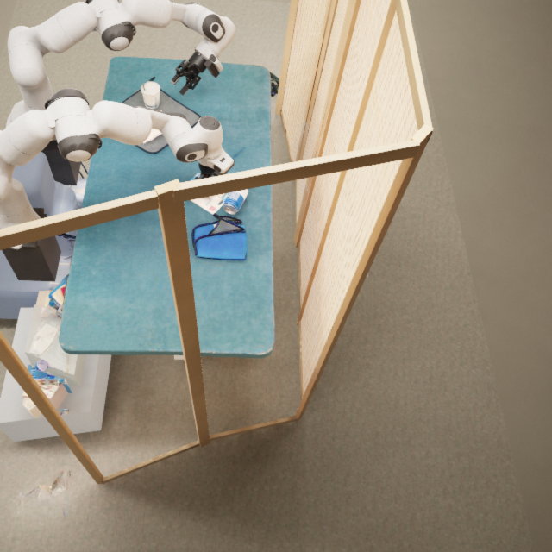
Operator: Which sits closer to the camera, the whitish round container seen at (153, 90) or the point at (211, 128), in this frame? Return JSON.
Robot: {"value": "point at (211, 128)"}
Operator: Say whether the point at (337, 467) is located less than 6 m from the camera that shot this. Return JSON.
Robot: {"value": true}
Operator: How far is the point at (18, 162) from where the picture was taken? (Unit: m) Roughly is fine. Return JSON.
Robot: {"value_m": 1.8}
